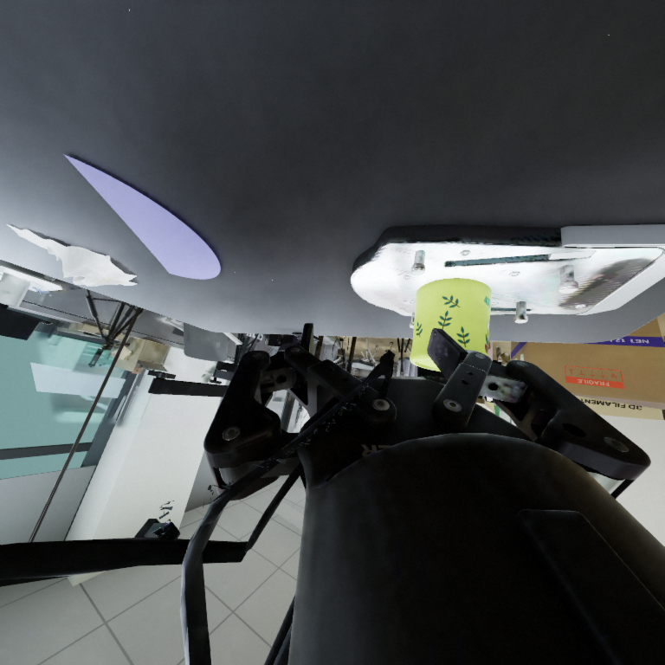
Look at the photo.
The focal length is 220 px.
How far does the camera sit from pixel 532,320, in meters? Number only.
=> 0.350
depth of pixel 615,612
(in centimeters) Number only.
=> 2.3
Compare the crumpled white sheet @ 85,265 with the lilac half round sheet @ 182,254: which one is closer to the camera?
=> lilac half round sheet
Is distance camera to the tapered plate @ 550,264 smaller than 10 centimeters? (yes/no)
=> no
